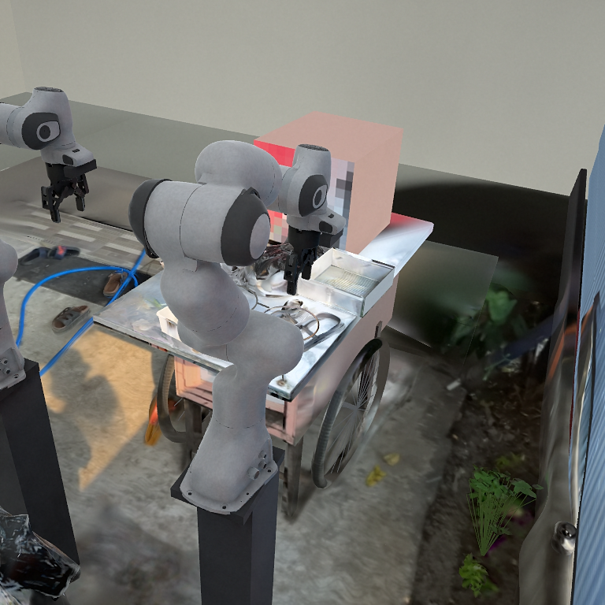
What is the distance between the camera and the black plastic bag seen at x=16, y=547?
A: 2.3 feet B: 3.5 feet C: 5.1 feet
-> B
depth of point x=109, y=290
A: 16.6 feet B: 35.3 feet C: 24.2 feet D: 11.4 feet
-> D
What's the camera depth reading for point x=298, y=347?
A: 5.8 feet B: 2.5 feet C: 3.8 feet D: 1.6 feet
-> C
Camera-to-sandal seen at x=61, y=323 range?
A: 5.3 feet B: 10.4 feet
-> B
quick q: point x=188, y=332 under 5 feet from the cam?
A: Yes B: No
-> A
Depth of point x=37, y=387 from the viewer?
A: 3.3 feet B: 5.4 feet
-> B
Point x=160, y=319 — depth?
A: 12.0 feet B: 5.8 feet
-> B
